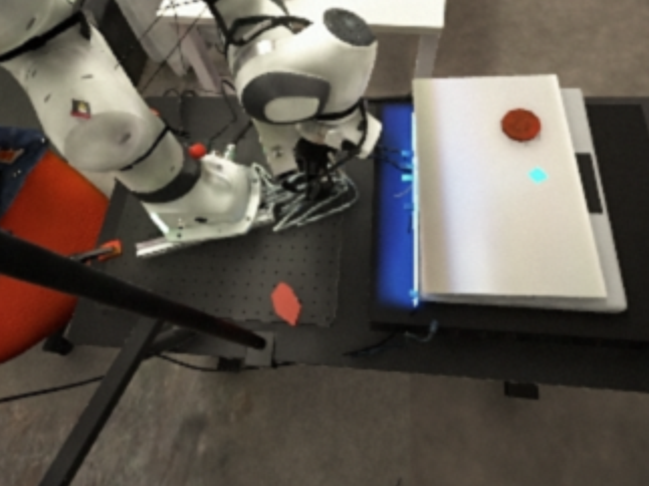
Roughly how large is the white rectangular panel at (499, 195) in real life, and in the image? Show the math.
Physical span ≈ 29.9 cm
Opposite edges: (414, 199), (602, 192)
Span in pixels = sqrt((602 - 414)^2 + (199 - 192)^2) = 188 px
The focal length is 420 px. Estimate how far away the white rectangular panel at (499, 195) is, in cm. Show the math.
Depth = focal length * physical span / span in pixels = 420 * 29.9 / 188 = 66.8 cm
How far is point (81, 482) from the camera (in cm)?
134.1
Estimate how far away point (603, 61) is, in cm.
180.9
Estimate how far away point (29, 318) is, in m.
1.008
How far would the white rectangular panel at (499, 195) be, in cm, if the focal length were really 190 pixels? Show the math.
Depth = focal length * physical span / span in pixels = 190 * 29.9 / 188 = 30.2 cm
